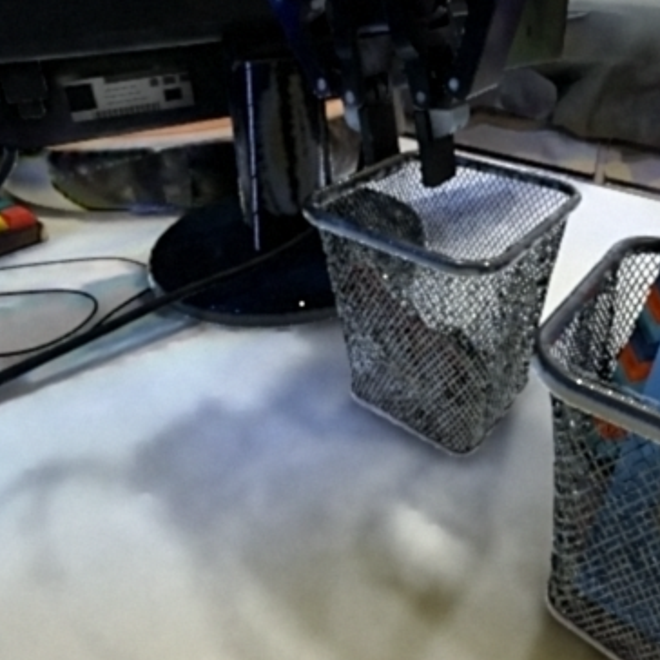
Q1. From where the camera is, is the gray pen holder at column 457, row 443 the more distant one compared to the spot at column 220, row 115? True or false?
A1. false

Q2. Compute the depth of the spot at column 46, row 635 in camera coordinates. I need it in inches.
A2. 9.3 inches

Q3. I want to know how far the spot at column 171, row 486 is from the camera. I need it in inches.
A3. 11.0 inches

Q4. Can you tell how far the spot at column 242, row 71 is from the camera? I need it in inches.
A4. 13.4 inches

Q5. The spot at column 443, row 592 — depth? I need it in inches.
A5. 9.0 inches

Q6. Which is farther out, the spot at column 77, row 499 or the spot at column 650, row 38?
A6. the spot at column 650, row 38

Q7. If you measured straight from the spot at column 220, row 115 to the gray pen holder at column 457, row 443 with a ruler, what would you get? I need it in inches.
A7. 10.3 inches

